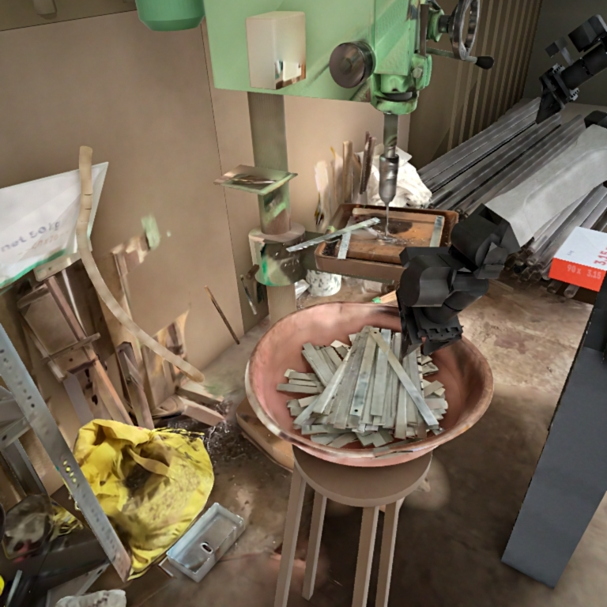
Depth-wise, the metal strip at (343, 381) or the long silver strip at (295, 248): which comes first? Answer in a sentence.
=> The metal strip is nearer the lens.
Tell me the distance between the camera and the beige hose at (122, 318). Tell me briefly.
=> Roughly 1.44 m from the viewpoint.
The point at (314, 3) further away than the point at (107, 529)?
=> no
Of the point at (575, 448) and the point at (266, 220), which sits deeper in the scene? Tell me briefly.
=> Looks like the point at (266, 220).
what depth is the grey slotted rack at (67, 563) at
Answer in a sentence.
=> It's about 1.28 m away.
